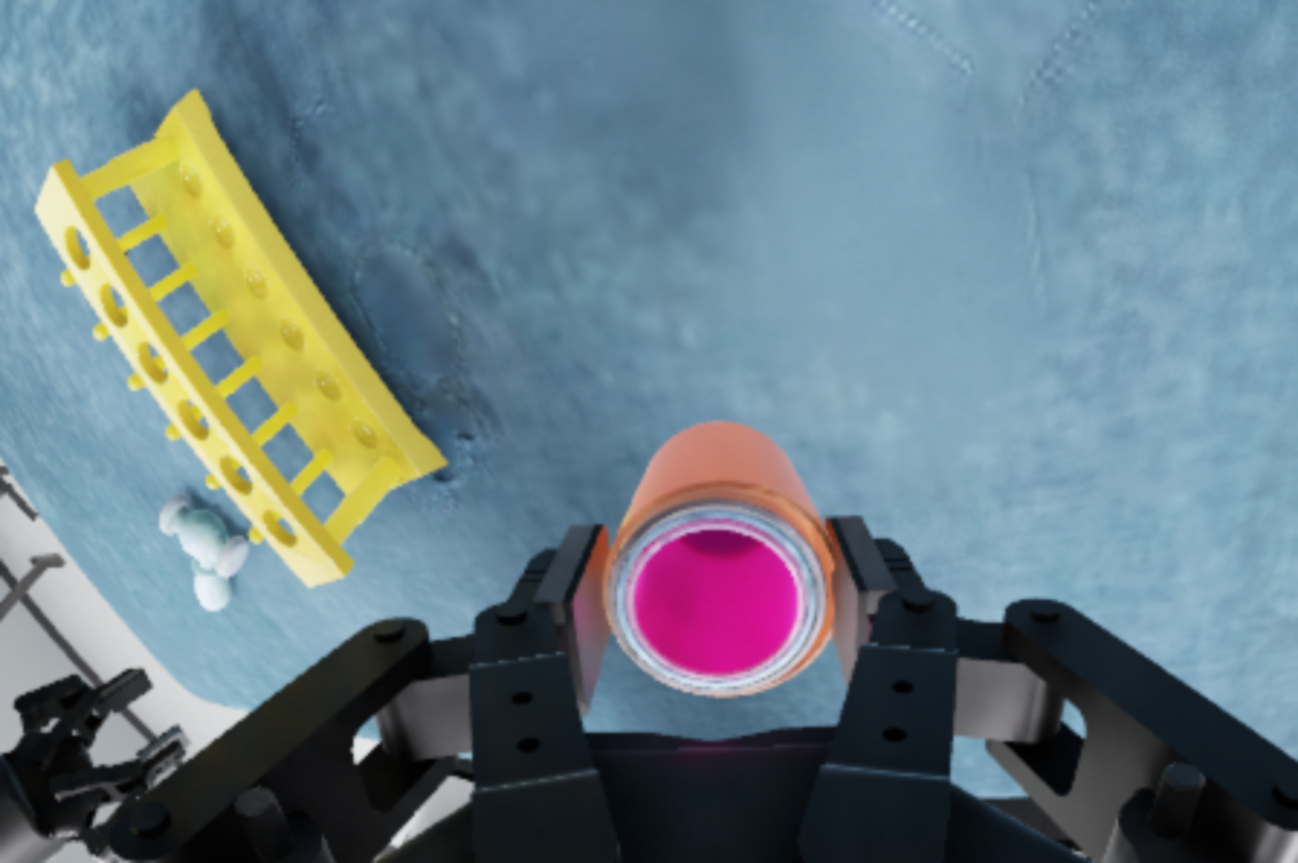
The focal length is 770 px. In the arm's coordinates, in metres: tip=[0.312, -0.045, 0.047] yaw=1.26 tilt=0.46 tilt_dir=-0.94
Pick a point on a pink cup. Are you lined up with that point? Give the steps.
Pink cup: at (722, 571)
Where the gripper would land: (759, 465)
Offset right in the picture ≈ -0.005 m
Offset up in the picture ≈ -0.018 m
Picture right, in the arm's axes = (cos(yaw), sin(yaw)) = (cos(1.26), sin(1.26)) = (0.306, 0.952)
Picture up, in the arm's axes = (-sin(yaw), cos(yaw)) = (-0.952, 0.306)
Move = offset right * picture right + offset up * picture up = -0.005 * (0.306, 0.952) + (-0.018) * (-0.952, 0.306) = (0.016, -0.010) m
Target = tip + move = (0.312, -0.045) + (0.016, -0.010) = (0.328, -0.055) m
Length of the move = sqrt(0.016^2 + (-0.010)^2) = 0.019 m
Lined up (within 0.02 m)? 0.019 < 0.02, so yes
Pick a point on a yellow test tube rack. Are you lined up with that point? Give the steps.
Yellow test tube rack: at (302, 351)
Where the gripper would land: (759, 465)
Offset right in the picture ≈ -0.253 m
Offset up in the picture ≈ -0.049 m, after correcting for the viewing angle (in raw pixels, the point is above the landing spot)
Picture right, in the arm's axes = (cos(yaw), sin(yaw)) = (cos(1.26), sin(1.26)) = (0.306, 0.952)
Picture up, in the arm's axes = (-sin(yaw), cos(yaw)) = (-0.952, 0.306)
Move = offset right * picture right + offset up * picture up = -0.253 * (0.306, 0.952) + (-0.049) * (-0.952, 0.306) = (-0.031, -0.256) m
Target = tip + move = (0.312, -0.045) + (-0.031, -0.256) = (0.281, -0.301) m
Length of the move = sqrt((-0.031)^2 + (-0.256)^2) = 0.258 m
Lined up (within 0.02 m)? 0.258 >= 0.02, so no
